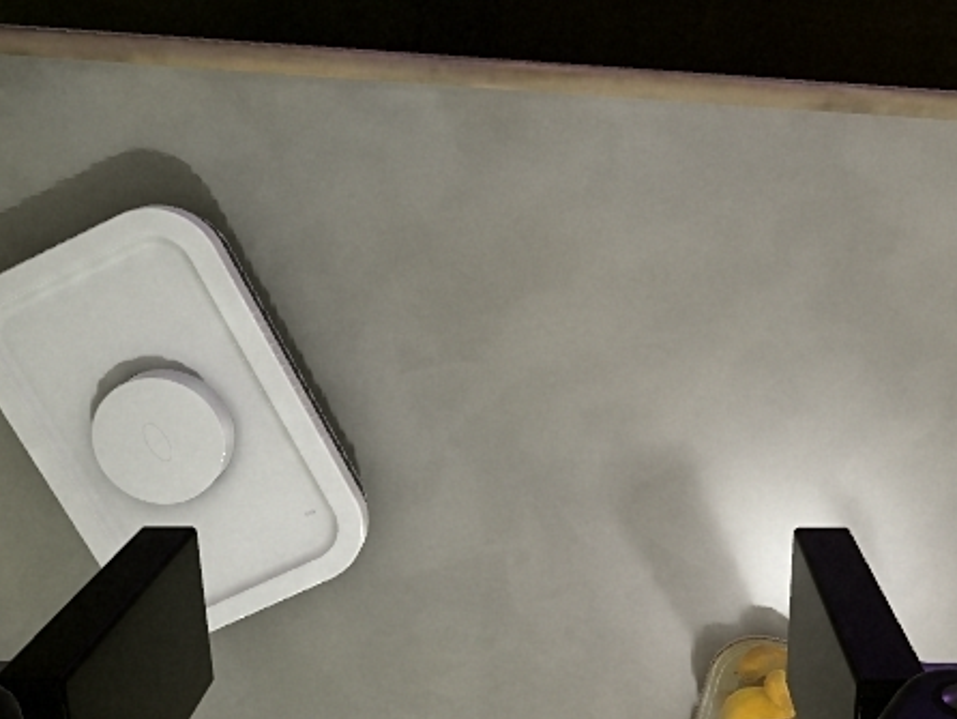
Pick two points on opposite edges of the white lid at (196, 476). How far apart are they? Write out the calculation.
Physical span ≈ 15.8 cm
Endpoints: (65, 240), (268, 605)
Apparent span = √((268 − 65)² + (605 − 240)²) = 418 px
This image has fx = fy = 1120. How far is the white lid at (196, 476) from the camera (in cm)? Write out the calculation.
Distance = focal length × physical span / apparent span = 1120 × 15.8 / 418 = 42.3 cm
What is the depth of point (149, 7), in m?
1.137
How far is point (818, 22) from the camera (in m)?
1.144
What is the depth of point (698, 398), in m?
0.463
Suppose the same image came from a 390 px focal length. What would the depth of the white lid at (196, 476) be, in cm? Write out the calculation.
Distance = focal length × physical span / apparent span = 390 × 15.8 / 418 = 14.7 cm
